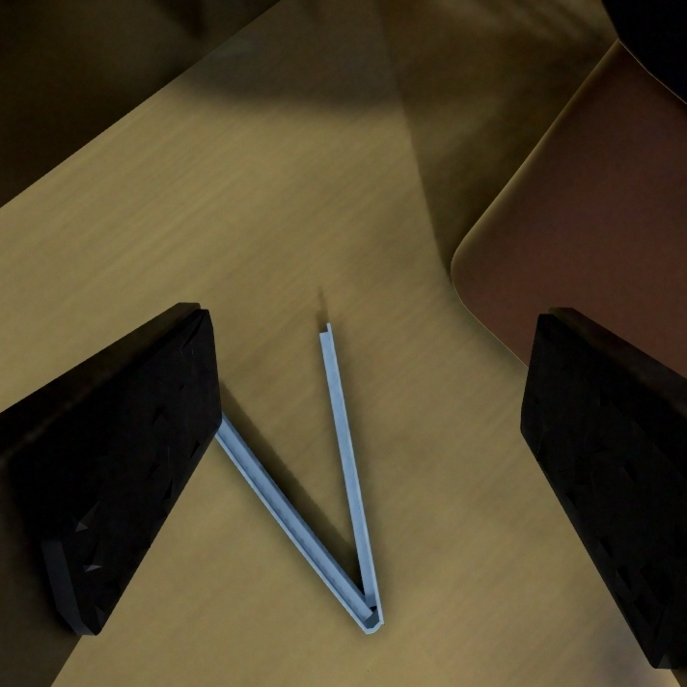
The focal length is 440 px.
Give me the depth of the light blue bag clip at (372, 622).
(1) 41.4 cm
(2) 19.5 cm
2
Depth of pixel (575, 45) from the viewer?
(1) 25.7 cm
(2) 53.0 cm
1
How far apart, point to point, are pixel (223, 88) and the light blue bag clip at (372, 622)?
(1) 28.8 cm
(2) 19.9 cm
1
the depth at pixel (447, 553)?
(1) 20.8 cm
(2) 9.8 cm
1
